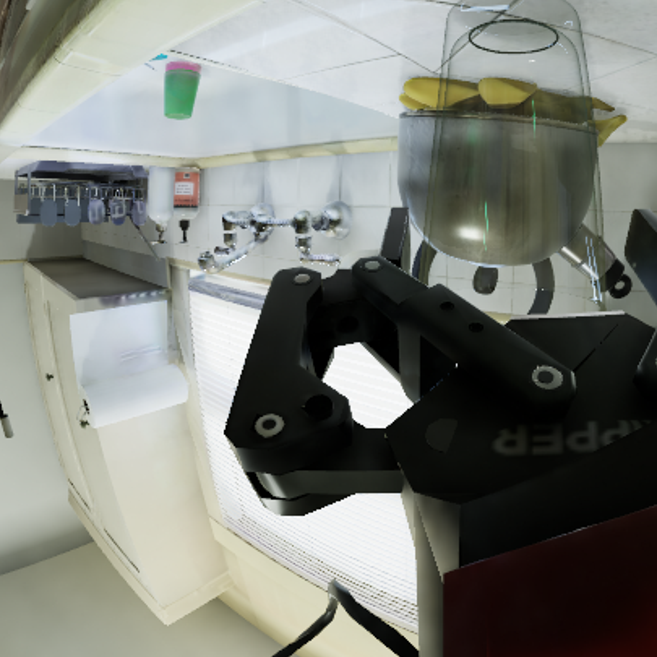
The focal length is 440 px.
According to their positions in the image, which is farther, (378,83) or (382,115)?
(382,115)

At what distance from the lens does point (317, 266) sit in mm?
844

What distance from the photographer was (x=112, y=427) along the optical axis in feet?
3.907

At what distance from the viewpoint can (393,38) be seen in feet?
0.644

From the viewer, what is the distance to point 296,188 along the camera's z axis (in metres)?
0.841

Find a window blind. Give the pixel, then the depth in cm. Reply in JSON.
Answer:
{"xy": [211, 317], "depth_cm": 115.5}

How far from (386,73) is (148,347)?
3.625 ft

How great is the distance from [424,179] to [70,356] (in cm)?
129.2

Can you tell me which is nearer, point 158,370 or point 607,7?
point 607,7

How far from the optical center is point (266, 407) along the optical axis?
0.269 ft

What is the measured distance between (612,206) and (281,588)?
1.500 m

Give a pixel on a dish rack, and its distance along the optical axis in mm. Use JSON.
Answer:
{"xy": [46, 203], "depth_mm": 823}

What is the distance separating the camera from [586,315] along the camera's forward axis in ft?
0.301

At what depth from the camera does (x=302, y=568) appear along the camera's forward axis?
1.213 meters

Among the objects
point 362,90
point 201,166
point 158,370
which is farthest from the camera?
point 158,370

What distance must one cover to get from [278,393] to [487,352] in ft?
0.132

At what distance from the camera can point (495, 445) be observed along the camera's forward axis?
0.236ft

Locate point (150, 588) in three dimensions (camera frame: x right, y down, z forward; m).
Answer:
(-0.691, 0.974, 1.368)

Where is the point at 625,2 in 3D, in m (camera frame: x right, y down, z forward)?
(0.120, -0.132, 0.113)
